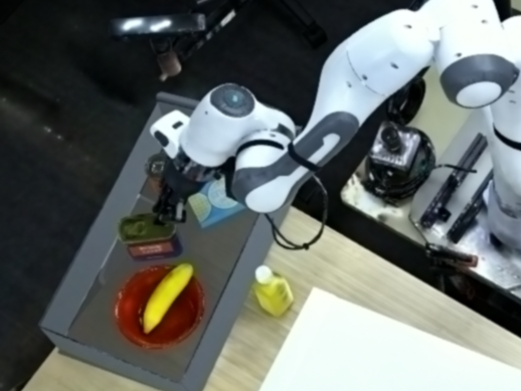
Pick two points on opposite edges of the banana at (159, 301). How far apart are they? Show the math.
True size ≈ 13.6 cm
Endpoints: (143, 324), (187, 263)
Apparent size = √((187 - 143)² + (324 - 263)²) = 75 px
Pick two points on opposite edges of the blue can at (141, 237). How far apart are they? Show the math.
True size ≈ 10.6 cm
Endpoints: (119, 240), (179, 233)
Apparent size = √((179 - 119)² + (240 - 233)²) = 60 px
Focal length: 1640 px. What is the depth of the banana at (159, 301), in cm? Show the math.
Distance = focal length · true size / apparent size = 1640 · 13.6 / 75 = 297.4 cm
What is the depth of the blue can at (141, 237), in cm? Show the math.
Distance = focal length · true size / apparent size = 1640 · 10.6 / 60 = 289.7 cm
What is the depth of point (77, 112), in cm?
432.9
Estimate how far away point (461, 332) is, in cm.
280.7
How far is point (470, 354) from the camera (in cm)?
234.3
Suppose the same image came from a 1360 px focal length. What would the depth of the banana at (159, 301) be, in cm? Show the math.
Distance = focal length · true size / apparent size = 1360 · 13.6 / 75 = 246.6 cm
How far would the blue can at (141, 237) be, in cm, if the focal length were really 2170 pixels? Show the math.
Distance = focal length · true size / apparent size = 2170 · 10.6 / 60 = 383.4 cm
